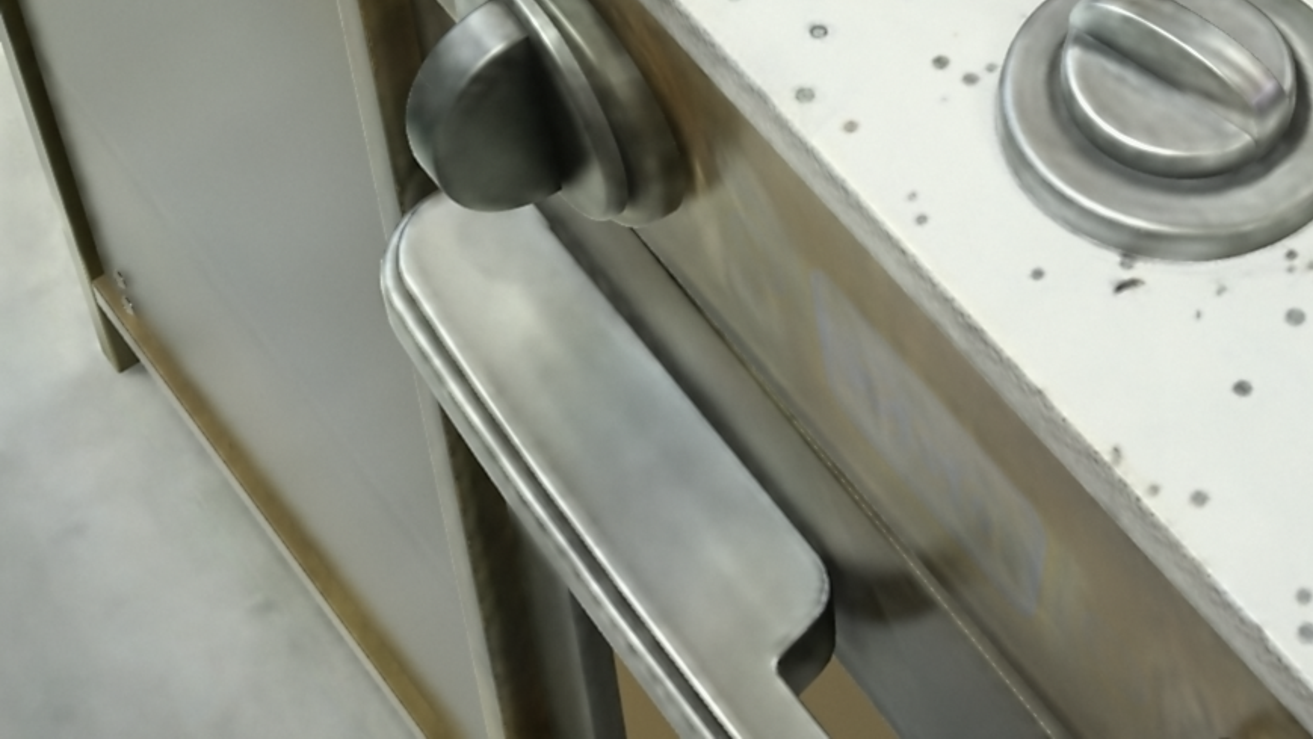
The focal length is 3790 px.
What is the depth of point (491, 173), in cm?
63.3
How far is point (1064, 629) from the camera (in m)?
0.58
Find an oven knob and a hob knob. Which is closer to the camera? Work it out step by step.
Oven knob: pixel (475, 135), depth ≈ 62.5 cm
Hob knob: pixel (1206, 70), depth ≈ 54.1 cm
Compare the depths: 54.1 < 62.5
Answer: hob knob
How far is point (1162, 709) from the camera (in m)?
0.56
